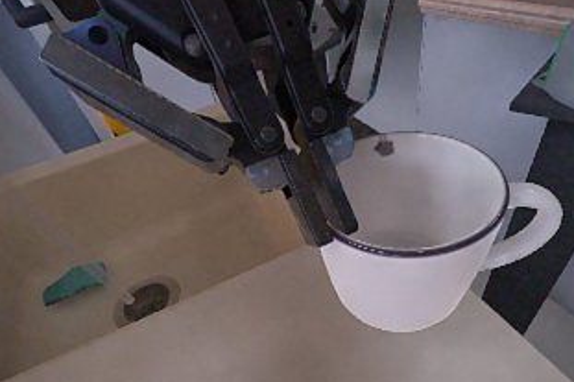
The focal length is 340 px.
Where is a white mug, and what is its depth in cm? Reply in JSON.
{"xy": [397, 266], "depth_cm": 12.3}
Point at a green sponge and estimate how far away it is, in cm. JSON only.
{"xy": [78, 281], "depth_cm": 53.3}
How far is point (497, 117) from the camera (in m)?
0.94
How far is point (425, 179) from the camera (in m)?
0.18
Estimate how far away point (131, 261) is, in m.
0.57
